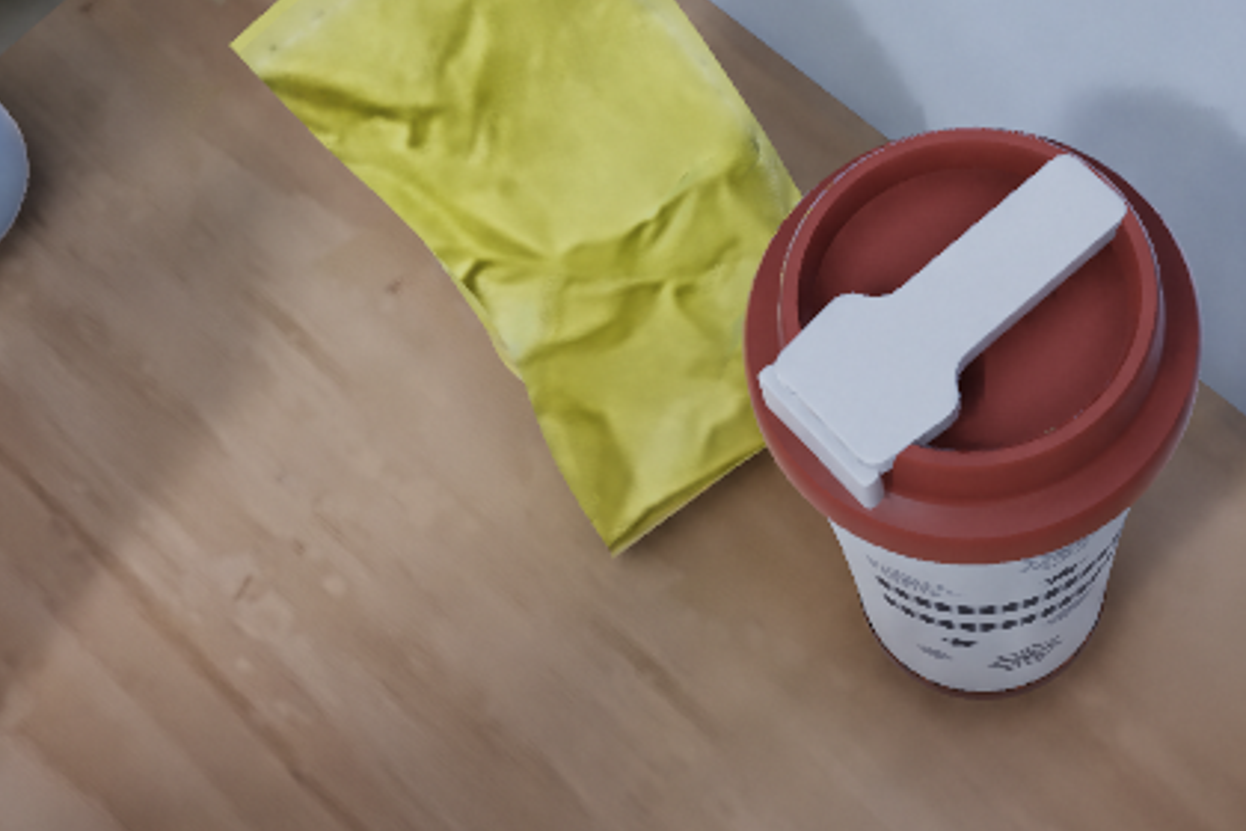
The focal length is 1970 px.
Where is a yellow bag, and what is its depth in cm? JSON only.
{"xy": [594, 146], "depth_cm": 45.5}
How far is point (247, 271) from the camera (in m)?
0.58
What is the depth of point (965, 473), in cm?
34.3
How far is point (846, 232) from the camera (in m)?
0.37
